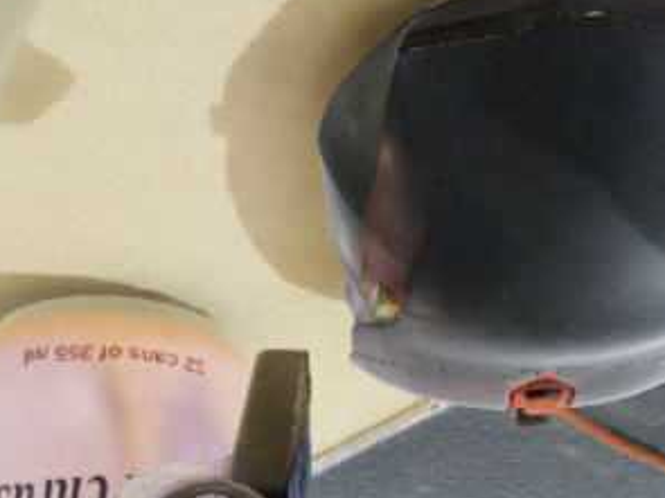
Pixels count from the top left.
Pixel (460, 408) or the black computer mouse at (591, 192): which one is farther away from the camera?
Pixel (460, 408).

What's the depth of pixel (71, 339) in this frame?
22.5 centimetres.

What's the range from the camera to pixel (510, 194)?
14.7 centimetres.

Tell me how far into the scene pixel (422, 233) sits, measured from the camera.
15.4 centimetres.

